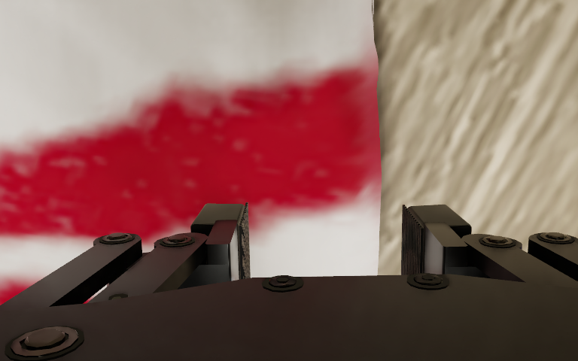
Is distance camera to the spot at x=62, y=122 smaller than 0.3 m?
Yes
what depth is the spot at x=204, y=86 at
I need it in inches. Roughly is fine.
About 6 in
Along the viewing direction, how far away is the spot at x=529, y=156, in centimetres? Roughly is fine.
About 16 cm
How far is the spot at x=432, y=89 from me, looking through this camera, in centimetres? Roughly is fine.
About 16 cm
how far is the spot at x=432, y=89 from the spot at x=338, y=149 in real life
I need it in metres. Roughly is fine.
About 0.03 m
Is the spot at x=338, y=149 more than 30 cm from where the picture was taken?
No
